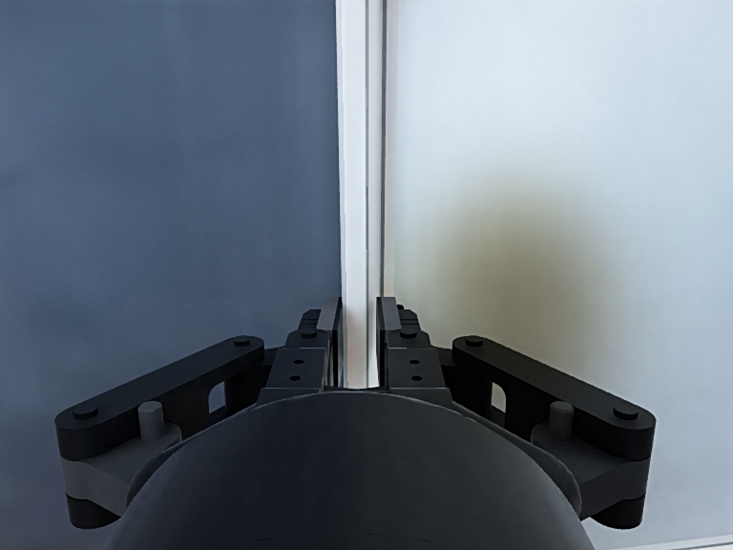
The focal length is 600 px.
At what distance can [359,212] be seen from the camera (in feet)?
0.62

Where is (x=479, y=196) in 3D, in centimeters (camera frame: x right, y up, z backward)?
(4.2, 2.9, -22.0)

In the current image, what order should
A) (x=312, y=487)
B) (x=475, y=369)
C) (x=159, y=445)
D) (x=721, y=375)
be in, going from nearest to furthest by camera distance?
(x=312, y=487), (x=159, y=445), (x=475, y=369), (x=721, y=375)

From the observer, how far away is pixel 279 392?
0.395ft

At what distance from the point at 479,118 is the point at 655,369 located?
0.467 feet

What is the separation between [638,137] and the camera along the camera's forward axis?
8.64 inches

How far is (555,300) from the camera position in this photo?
0.796ft

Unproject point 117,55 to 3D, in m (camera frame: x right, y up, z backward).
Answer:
(-0.085, 0.075, -0.203)

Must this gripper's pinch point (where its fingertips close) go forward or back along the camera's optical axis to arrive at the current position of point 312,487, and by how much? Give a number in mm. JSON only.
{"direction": "back", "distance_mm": 150}

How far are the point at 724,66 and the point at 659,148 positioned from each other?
34 millimetres

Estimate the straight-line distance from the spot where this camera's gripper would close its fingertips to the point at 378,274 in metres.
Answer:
0.02

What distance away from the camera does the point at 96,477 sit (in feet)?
0.40

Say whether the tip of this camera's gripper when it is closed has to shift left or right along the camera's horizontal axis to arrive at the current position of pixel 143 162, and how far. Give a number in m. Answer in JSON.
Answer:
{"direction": "left", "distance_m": 0.080}

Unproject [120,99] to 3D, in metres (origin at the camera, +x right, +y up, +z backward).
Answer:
(-0.086, 0.061, -0.209)

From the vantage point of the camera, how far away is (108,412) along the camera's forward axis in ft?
0.42

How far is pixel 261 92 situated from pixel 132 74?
1.74 inches

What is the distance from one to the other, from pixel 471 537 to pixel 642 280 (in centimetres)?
21.6

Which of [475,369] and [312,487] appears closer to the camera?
[312,487]

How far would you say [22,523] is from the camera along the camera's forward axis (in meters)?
0.28

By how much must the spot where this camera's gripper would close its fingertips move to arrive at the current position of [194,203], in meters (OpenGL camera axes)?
(-0.064, 0.047, -0.019)

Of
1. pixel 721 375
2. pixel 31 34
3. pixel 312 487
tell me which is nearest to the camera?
pixel 312 487

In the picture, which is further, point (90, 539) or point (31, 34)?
point (90, 539)

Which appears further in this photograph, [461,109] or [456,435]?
[461,109]

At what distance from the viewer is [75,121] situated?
0.684 feet

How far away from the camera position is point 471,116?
0.21 metres

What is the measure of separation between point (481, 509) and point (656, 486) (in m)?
0.28

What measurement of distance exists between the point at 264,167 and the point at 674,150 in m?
0.15
